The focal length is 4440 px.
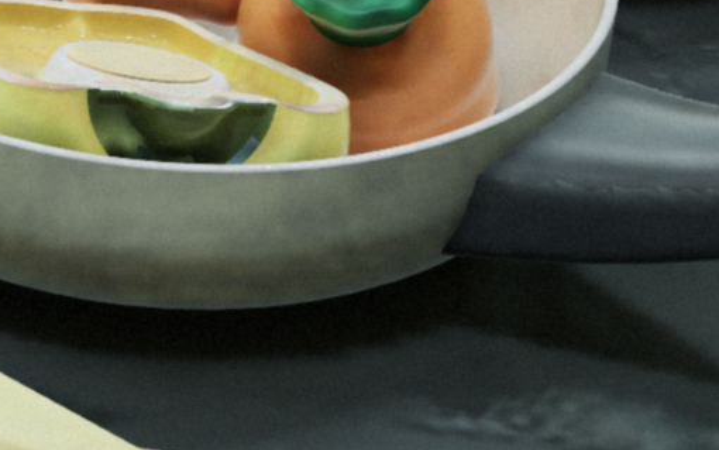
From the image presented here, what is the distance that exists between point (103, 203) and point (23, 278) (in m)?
0.019

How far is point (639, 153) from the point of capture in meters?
0.542

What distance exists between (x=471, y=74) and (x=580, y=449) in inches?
2.43

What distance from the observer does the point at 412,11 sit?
560 mm

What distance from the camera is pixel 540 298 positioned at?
567 millimetres

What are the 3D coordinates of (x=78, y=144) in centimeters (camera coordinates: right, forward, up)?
(-3.4, 53.4, 1.0)

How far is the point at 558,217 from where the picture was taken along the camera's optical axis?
1.776 feet

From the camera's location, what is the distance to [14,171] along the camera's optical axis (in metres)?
0.526

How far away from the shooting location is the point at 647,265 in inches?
22.71

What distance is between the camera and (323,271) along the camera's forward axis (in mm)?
539

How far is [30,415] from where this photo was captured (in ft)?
1.530

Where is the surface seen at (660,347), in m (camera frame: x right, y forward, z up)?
(0.038, 0.560, -0.015)

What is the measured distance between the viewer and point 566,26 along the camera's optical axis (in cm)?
59.4

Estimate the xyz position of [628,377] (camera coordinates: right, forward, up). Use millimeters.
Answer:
(33, 553, -19)
